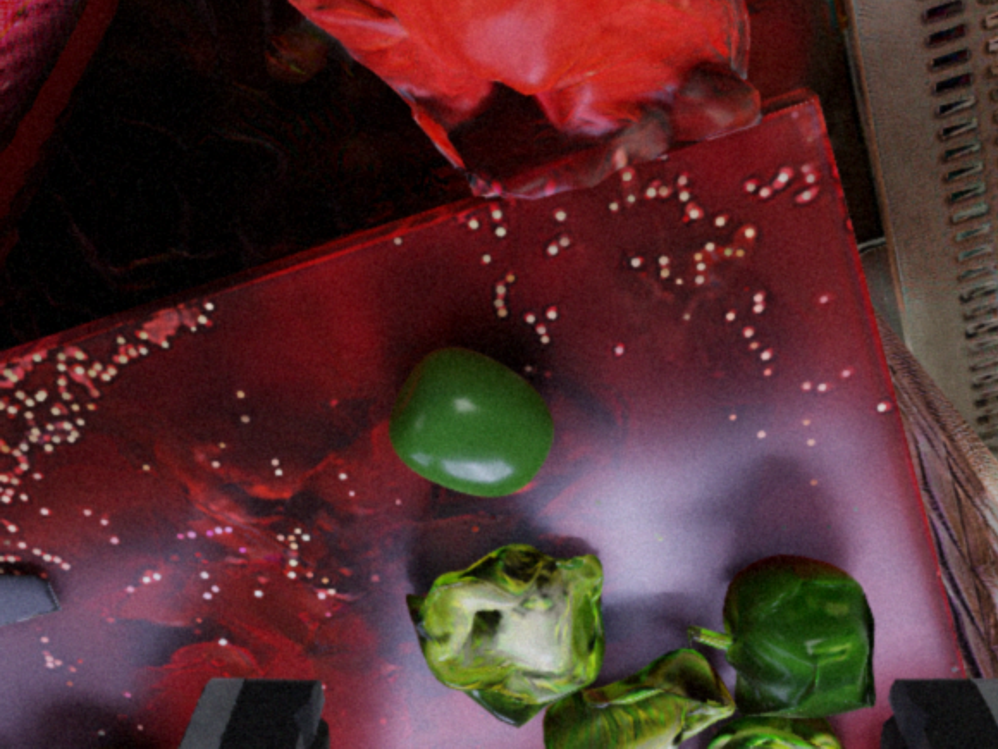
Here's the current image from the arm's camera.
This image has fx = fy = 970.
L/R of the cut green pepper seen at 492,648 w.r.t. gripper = left
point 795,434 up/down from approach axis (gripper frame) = down: 142 mm
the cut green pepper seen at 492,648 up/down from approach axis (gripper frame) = down: 243 mm
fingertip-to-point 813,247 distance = 323 mm
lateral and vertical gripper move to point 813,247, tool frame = right: 108 mm; down: 45 mm
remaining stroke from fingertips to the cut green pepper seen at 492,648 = 265 mm
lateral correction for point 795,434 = right
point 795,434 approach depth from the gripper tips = 303 mm
